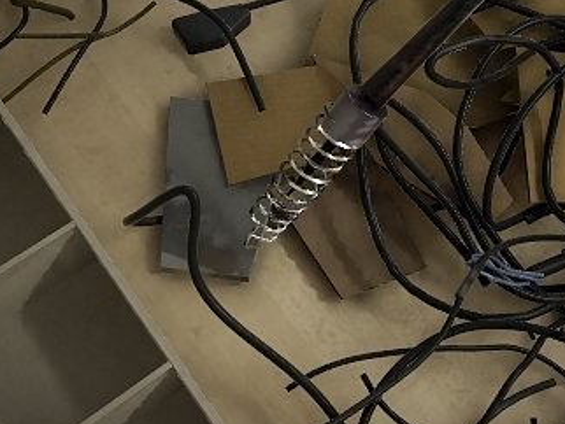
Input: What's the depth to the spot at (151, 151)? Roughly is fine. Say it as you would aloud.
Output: Fifty-nine centimetres.
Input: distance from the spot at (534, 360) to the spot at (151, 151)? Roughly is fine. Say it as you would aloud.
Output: Twenty-nine centimetres.
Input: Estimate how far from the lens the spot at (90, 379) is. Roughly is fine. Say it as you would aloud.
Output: Fifty-three centimetres.
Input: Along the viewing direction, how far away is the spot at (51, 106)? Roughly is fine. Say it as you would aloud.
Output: Fifty-eight centimetres.
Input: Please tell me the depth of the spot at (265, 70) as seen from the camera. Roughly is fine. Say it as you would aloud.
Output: Sixty-one centimetres.
